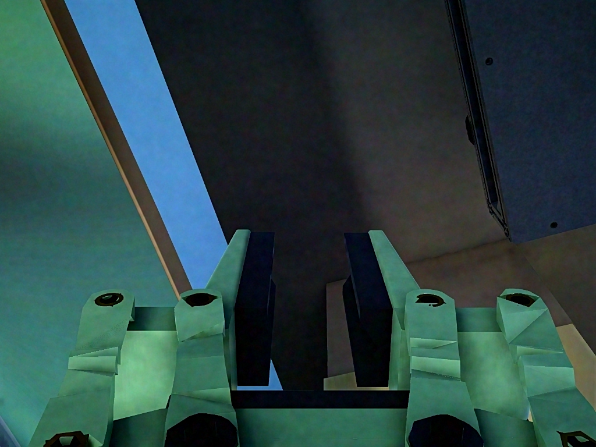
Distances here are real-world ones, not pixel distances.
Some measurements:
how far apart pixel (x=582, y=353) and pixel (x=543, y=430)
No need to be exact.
around 87 centimetres
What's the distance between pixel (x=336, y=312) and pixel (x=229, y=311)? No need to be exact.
around 106 centimetres
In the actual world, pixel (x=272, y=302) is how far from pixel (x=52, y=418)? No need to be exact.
around 9 centimetres
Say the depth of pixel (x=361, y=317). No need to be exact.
around 13 centimetres
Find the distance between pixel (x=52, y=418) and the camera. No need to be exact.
around 9 centimetres
